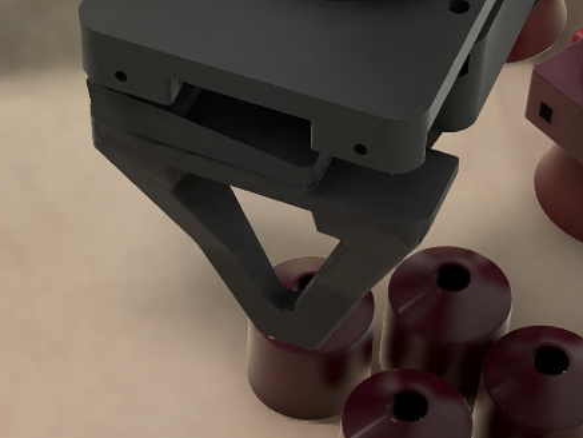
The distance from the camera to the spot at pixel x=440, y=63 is 32 cm.
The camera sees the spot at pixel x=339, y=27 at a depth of 33 cm.
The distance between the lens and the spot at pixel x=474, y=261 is 45 cm.
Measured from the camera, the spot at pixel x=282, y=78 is 32 cm away.
